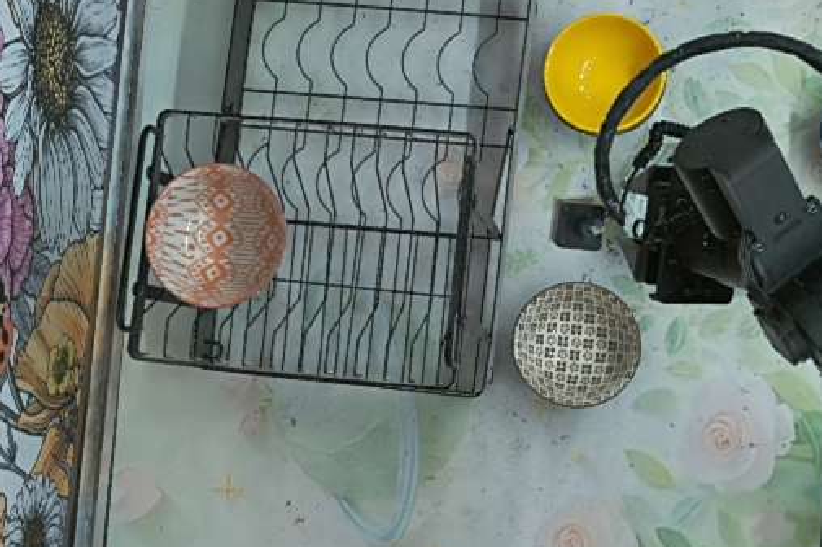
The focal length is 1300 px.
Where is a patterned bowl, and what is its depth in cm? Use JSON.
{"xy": [210, 214], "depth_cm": 108.6}
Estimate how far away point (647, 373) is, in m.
1.254
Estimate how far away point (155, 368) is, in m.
1.300
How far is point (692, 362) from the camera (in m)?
1.250
